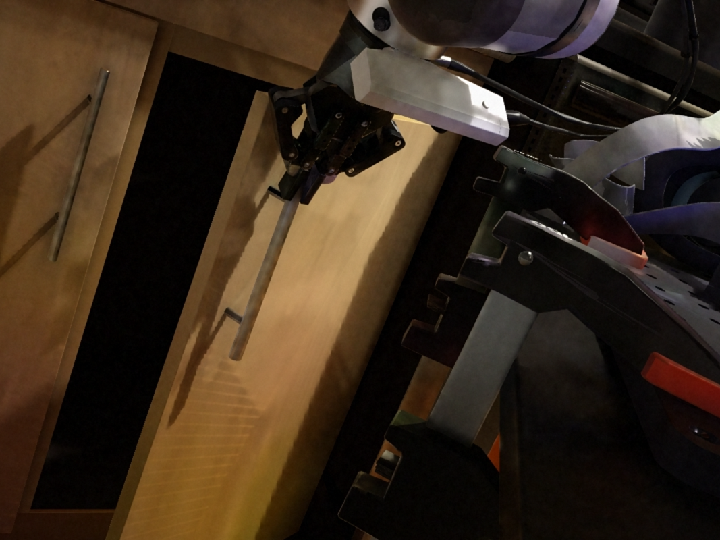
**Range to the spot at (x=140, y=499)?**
85.0 cm

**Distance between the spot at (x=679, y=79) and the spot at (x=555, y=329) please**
41.7 cm

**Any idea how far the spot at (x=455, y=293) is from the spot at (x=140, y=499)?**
49.1 cm

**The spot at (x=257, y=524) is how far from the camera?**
110.9 cm

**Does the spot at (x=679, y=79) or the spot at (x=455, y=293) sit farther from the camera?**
the spot at (x=679, y=79)

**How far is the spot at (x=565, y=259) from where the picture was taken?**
28.6 cm

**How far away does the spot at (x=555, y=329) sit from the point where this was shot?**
35.7 cm

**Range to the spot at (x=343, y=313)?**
102.0 cm

